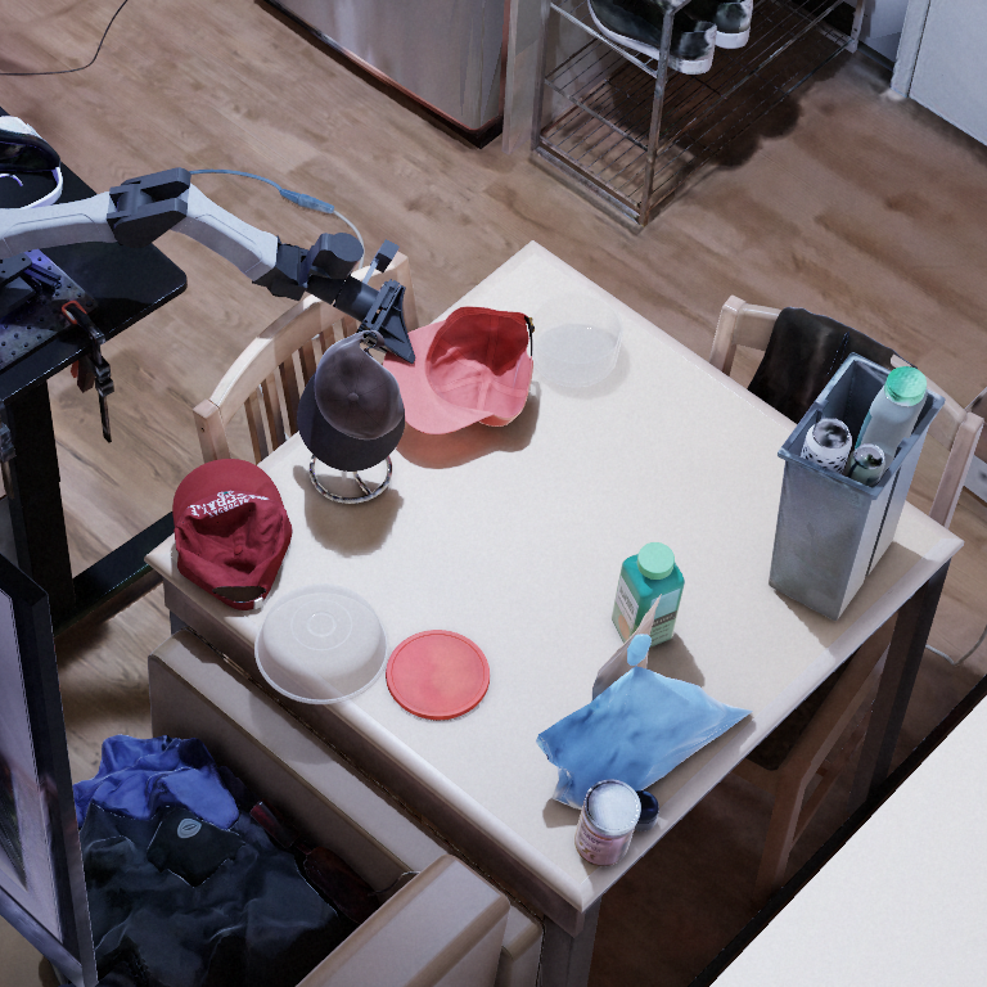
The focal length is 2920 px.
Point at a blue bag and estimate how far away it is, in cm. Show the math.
Location: (634, 720)
Edge pixels: (565, 804), (685, 682)
Size in pixels = √((685 − 565)² + (804 − 682)²) = 171 px
True size ≈ 25.3 cm
Distance = focal length × true size / size in pixels = 2920 × 25.3 / 171 = 432.0 cm
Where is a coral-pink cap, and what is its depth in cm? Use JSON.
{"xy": [486, 363], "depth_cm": 476.4}
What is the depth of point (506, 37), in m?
5.938
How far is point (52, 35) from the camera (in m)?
6.278
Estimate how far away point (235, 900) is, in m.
4.402
